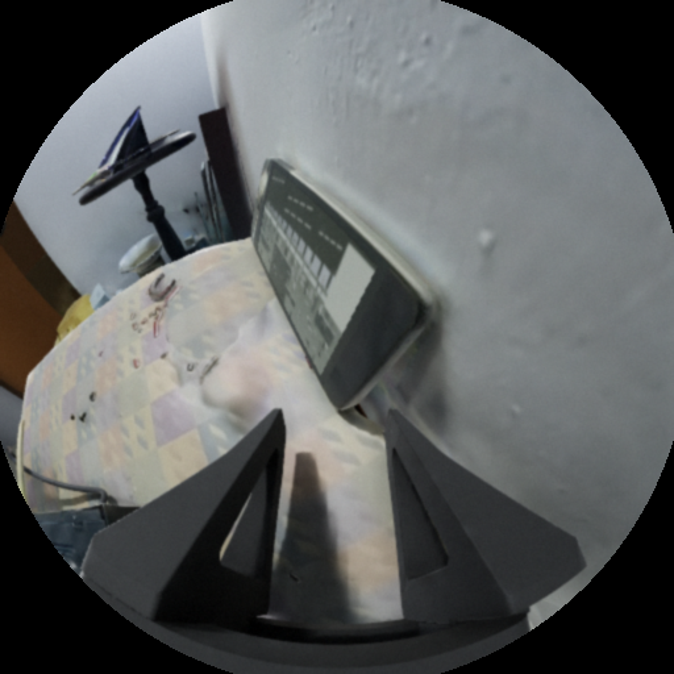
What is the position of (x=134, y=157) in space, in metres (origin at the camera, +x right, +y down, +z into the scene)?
(-0.315, -0.280, 0.207)

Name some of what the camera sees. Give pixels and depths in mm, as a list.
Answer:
- phone [321,296]: 99 mm

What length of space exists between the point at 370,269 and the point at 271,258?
8.9cm

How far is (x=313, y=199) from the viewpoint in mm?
91

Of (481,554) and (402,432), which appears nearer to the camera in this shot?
(481,554)

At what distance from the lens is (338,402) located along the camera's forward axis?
4.01 inches

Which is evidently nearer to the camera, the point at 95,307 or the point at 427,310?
the point at 427,310

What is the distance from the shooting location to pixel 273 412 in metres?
0.08

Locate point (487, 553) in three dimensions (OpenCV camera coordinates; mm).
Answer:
(23, 33, 21)

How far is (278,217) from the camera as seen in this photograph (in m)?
0.12

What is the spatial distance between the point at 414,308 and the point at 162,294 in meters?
0.18

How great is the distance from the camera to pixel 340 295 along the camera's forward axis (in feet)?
0.29

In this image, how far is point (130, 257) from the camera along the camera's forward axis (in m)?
0.49

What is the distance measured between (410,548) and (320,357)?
85mm

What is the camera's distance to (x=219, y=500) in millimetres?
36

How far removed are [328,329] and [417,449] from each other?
59mm

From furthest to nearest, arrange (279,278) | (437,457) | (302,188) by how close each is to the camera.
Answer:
(279,278)
(302,188)
(437,457)

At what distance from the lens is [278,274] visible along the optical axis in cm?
13.5
